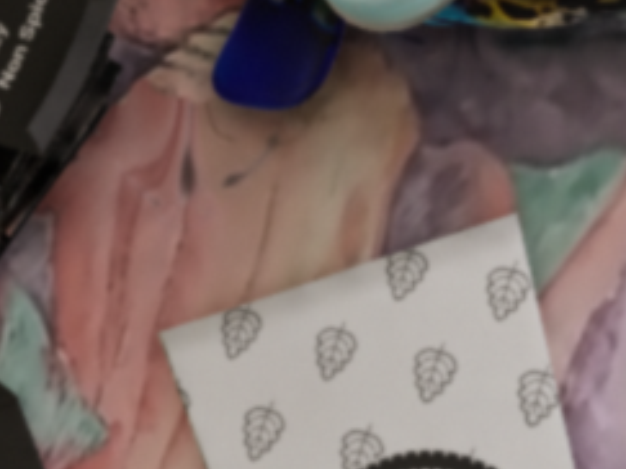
measured depth of point (271, 367) (cm) ... 34
true distance point (271, 367) to point (524, 287) (cm) ... 8
3D dist point (508, 189) to point (472, 83) (cm) ... 4
point (168, 282) depth from viewpoint (cm) ... 36
camera-to-point (524, 287) distance (cm) ... 32
depth at point (101, 292) (cm) ... 37
